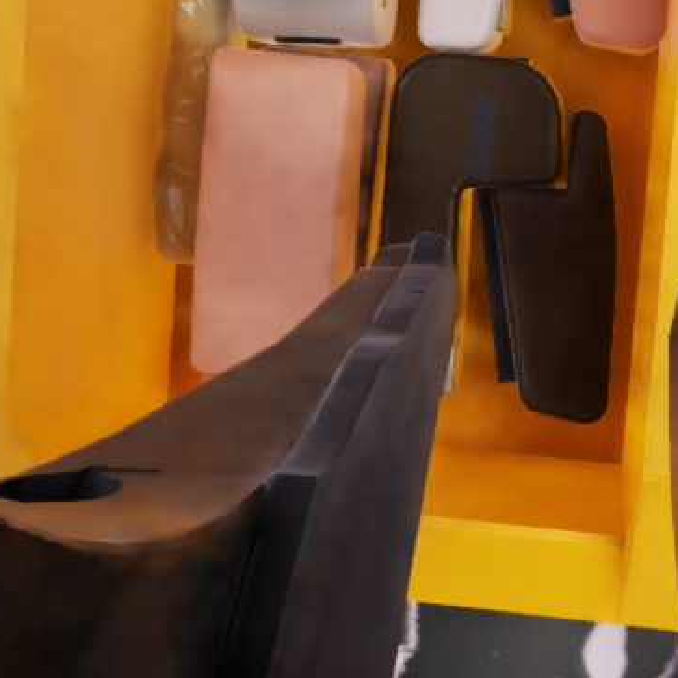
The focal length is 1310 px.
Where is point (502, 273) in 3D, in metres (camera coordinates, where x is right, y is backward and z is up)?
(0.029, -0.232, 0.012)

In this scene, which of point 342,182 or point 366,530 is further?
point 342,182

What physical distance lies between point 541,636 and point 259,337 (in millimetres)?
93

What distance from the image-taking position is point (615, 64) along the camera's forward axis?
0.800ft

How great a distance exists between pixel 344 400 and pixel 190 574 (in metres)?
0.03

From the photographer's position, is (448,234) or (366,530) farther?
(448,234)

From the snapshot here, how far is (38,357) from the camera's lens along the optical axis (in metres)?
0.21

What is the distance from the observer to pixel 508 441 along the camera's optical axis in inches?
10.28

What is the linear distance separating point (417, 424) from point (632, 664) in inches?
6.34

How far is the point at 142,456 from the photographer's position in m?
0.09

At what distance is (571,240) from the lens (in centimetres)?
22.7

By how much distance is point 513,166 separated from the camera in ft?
0.74

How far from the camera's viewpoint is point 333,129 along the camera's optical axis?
213mm

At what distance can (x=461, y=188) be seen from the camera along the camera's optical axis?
23.0cm

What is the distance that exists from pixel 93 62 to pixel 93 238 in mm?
30

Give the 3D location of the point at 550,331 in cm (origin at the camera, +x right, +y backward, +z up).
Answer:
(3.8, -23.1, 0.1)
